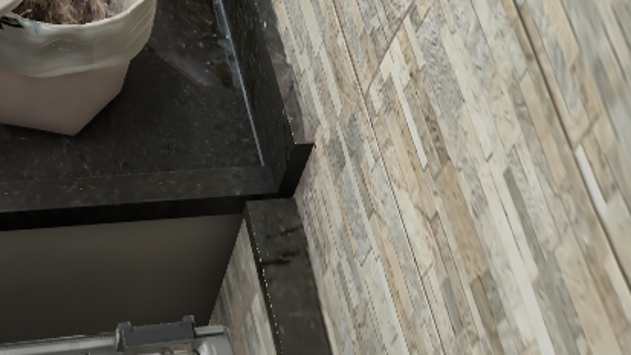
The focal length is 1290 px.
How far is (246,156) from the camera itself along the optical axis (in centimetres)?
162.6

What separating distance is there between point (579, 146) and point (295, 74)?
2.139ft

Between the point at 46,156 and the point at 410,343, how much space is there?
0.543m

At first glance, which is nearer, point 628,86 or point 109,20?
point 628,86

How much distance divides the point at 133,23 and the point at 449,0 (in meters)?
0.431

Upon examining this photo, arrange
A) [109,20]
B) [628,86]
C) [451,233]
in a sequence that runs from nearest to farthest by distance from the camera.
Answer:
[628,86], [451,233], [109,20]

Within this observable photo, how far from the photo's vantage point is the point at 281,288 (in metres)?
1.501

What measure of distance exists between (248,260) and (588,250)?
715mm

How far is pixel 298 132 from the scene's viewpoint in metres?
1.507

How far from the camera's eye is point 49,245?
5.233 feet

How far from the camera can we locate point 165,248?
167.0cm

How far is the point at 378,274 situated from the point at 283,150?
0.263 metres

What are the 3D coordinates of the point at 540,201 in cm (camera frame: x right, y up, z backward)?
(17.6, -1.9, -101.6)

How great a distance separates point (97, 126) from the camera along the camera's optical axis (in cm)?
160.1

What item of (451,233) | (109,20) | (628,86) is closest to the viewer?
(628,86)

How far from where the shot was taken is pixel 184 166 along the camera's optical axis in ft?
5.236

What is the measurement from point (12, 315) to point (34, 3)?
0.485m

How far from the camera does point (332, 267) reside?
1472 millimetres

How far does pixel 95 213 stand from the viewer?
1.523m

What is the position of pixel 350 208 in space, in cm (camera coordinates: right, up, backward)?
(3.8, -3.4, -140.2)

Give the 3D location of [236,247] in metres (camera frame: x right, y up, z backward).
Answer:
(-0.102, -0.090, -1.655)

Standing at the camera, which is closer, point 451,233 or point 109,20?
point 451,233
